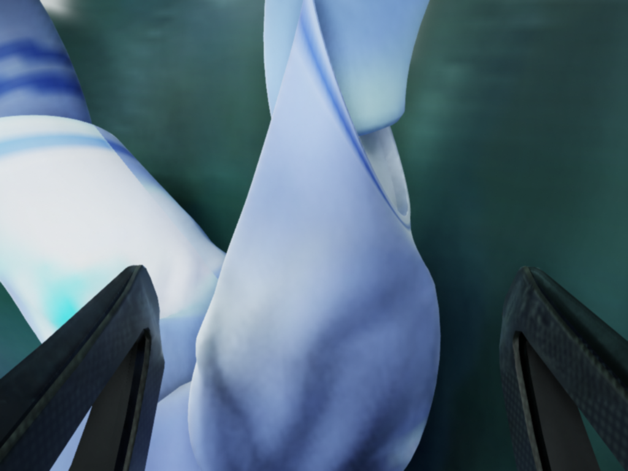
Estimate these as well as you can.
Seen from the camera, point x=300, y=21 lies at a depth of 9.0 centimetres.
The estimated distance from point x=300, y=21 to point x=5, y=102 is 11.1 centimetres.
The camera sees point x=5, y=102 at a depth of 15.0 centimetres.
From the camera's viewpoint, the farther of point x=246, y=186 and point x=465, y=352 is point x=246, y=186.
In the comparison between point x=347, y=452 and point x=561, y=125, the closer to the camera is point x=347, y=452.
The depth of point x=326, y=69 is 8.1 centimetres.
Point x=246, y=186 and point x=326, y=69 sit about 11.1 centimetres from each other.
